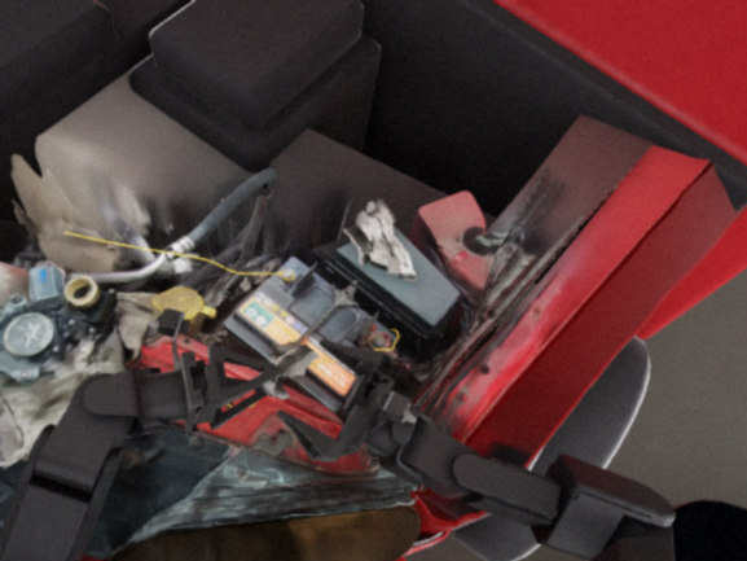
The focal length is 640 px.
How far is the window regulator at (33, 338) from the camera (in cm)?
82.0
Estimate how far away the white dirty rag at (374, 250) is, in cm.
107.6
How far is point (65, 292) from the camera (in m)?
0.883
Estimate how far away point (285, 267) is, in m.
1.093
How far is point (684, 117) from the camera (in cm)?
125.4
